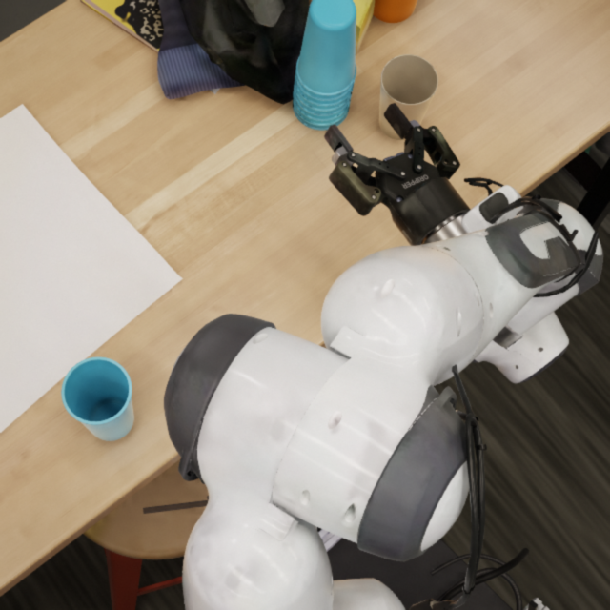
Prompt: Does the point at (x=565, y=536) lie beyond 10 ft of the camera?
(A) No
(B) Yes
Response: A

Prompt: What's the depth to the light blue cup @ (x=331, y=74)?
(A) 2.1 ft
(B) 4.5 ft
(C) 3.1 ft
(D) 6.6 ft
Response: B

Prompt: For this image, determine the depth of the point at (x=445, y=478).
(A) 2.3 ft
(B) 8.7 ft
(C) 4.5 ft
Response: A

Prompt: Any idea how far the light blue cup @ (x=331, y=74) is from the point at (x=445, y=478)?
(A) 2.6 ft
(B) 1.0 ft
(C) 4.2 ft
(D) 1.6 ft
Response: A

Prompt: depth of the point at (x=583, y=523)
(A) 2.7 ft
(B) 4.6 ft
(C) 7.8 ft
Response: C

